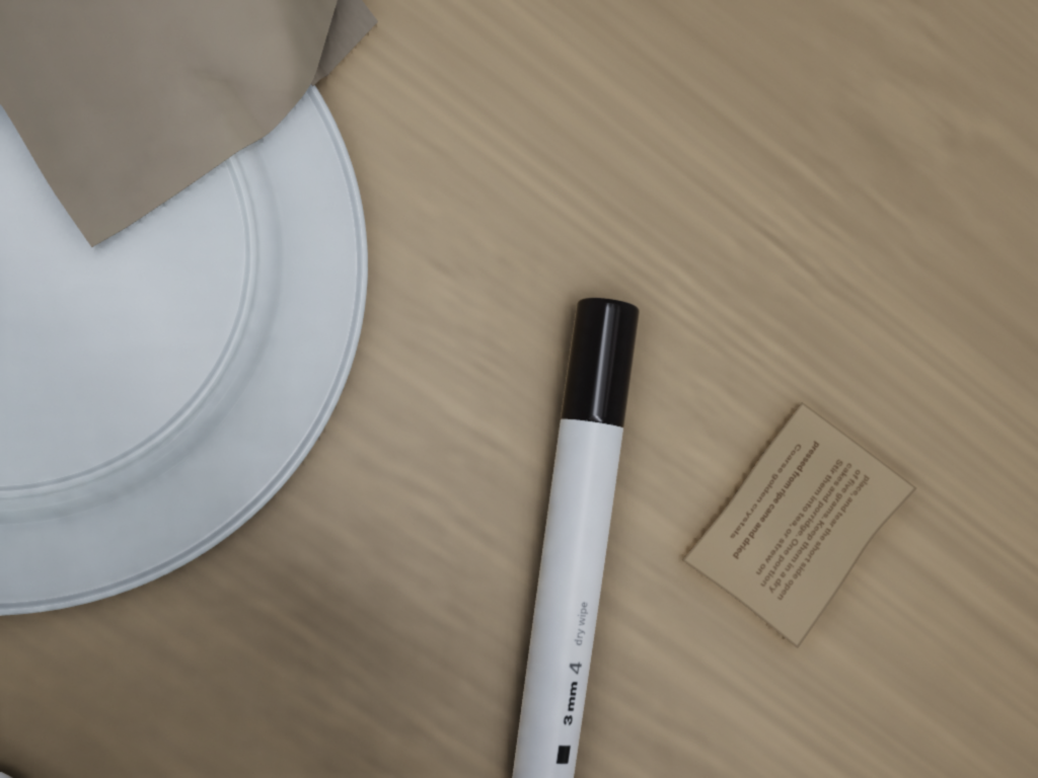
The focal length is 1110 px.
Prompt: I'm about to grab the brown sugar packet at (822, 508). How wide is it?
Response: Close to 6.2 cm.

Prompt: camera to the brown sugar packet at (822, 508) distance pls
Response: 34.1 cm from the camera.

Prompt: depth of the white black marker at (574, 469)
Response: Estimated at 31.0 cm.

